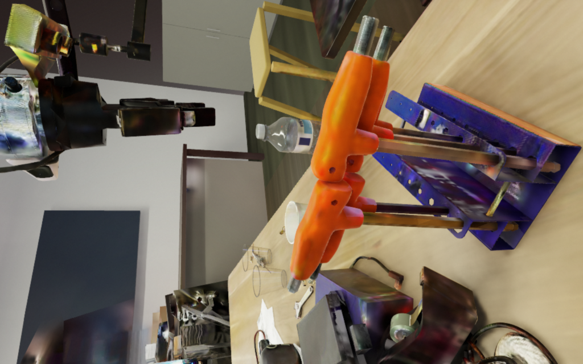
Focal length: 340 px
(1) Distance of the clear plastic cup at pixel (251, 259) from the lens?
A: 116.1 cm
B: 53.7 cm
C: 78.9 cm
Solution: A
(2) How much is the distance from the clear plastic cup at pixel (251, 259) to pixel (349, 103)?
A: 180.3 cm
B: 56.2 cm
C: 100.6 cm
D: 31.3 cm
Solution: C
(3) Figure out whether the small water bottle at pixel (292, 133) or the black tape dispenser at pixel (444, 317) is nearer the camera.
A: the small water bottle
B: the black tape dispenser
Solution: B
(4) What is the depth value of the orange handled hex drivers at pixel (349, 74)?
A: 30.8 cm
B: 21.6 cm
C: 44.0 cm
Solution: B
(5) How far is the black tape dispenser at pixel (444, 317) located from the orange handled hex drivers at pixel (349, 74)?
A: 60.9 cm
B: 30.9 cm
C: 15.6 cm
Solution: B
